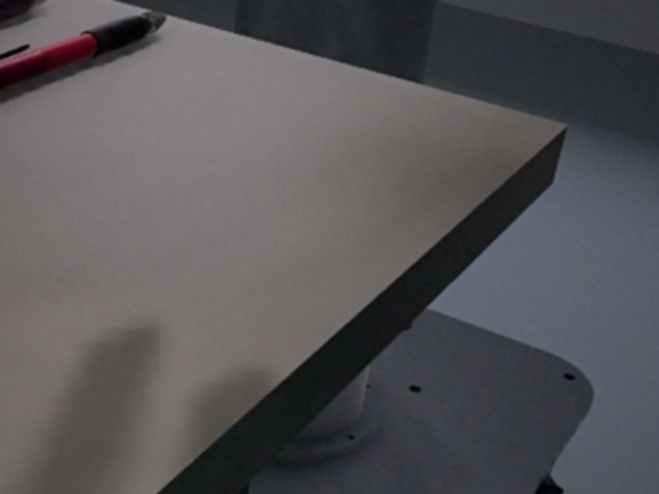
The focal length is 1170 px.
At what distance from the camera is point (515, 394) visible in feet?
3.904

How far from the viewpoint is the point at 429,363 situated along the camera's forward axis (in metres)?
1.219

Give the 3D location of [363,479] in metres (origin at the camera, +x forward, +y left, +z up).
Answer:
(1.031, -0.030, -0.205)

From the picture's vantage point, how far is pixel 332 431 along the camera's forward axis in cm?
105.8

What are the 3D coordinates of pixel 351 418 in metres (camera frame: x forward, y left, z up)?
(1.073, -0.020, -0.157)

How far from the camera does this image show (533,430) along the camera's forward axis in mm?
1138

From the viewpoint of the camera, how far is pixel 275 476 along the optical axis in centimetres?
101.6

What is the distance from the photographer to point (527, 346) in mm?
1277

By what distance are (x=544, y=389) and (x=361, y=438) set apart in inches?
9.20

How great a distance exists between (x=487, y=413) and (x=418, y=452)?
106 mm

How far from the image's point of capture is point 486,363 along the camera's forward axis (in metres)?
1.235

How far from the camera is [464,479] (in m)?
1.052

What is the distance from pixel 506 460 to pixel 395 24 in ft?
1.398

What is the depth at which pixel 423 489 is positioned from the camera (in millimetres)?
1030

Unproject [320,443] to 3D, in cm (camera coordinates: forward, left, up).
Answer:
(104.8, 0.7, -17.7)

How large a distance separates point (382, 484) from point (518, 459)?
0.466 feet
